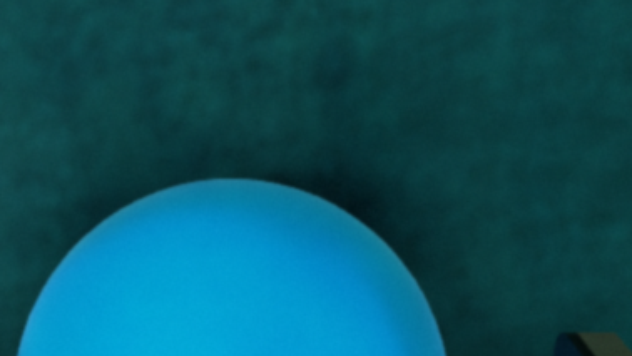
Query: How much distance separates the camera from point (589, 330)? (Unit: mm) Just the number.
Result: 184
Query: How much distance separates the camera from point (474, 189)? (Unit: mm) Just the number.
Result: 177
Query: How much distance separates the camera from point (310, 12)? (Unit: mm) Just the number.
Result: 169
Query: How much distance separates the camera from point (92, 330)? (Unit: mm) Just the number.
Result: 126
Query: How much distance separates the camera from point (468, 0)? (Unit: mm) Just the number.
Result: 170
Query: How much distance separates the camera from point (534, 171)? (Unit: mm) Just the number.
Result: 177
